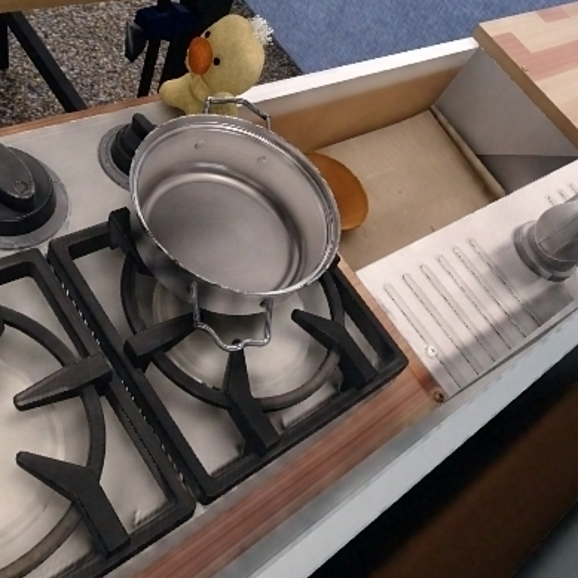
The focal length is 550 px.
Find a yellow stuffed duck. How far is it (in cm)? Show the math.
Pixel: (225, 52)
Endpoints: (190, 44), (252, 86)
Size in pixels = √((252 - 190)² + (86 - 44)²) = 75 px
Real size ≈ 3.7 cm
Distance from the camera = focal length × real size / size in pixels = 550 × 3.7 / 75 = 27.1 cm
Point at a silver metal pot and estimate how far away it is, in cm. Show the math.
Pixel: (216, 228)
Endpoints: (150, 132), (295, 291)
Size in pixels = √((295 - 150)² + (291 - 132)²) = 215 px
Real size ≈ 9.6 cm
Distance from the camera = focal length × real size / size in pixels = 550 × 9.6 / 215 = 24.6 cm
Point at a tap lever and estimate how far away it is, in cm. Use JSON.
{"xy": [566, 222], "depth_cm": 33.2}
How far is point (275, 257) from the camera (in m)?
0.274
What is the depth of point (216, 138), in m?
0.267
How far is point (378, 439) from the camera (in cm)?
28.8
